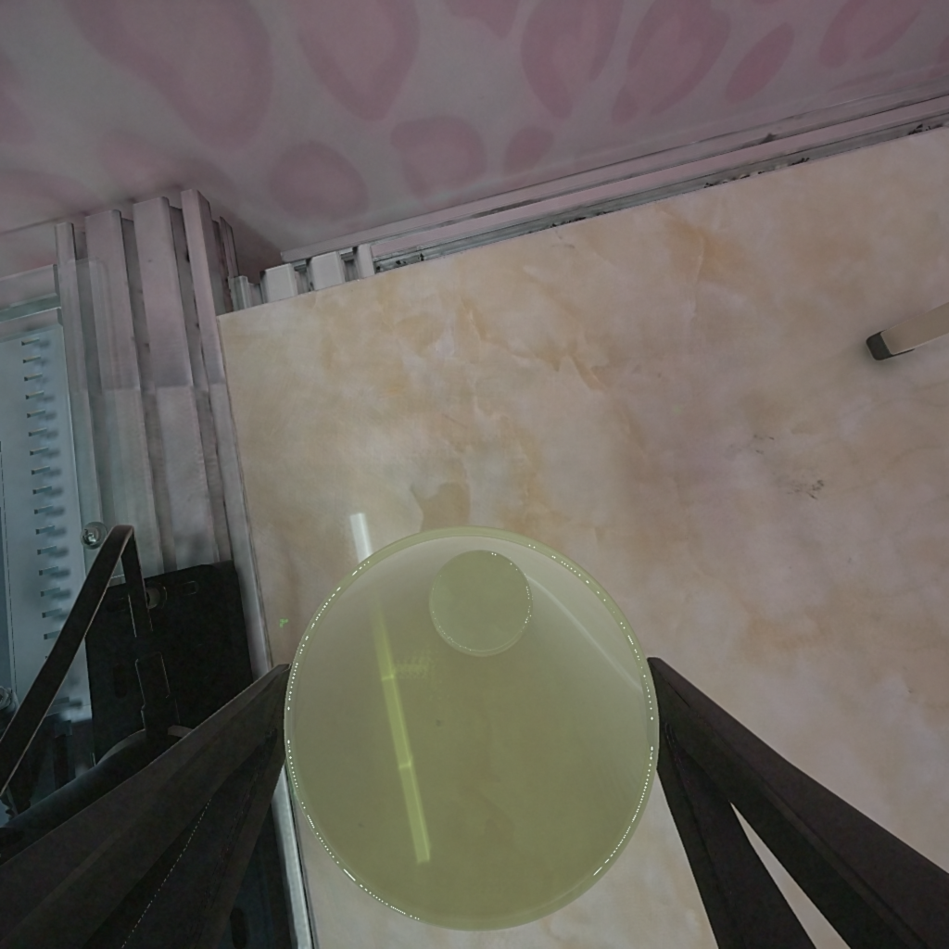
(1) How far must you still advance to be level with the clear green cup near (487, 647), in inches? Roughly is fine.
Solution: Approx. 2 in.
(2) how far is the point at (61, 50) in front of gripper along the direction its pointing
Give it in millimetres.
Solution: Around 139 mm forward.
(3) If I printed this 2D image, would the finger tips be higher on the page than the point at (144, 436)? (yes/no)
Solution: No.
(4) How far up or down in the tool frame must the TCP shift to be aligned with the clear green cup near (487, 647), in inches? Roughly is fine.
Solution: Shift 2 in down.
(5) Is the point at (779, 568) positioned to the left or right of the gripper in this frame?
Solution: It's right for the point at (779, 568).
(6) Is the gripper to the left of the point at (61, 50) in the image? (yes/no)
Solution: No.
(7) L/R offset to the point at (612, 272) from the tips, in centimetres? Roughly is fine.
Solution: My estimate is 8 cm to the right.
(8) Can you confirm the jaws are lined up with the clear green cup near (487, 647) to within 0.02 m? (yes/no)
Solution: No.
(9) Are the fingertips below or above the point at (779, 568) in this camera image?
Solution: The fingertips appear below the point at (779, 568) in the camera image.
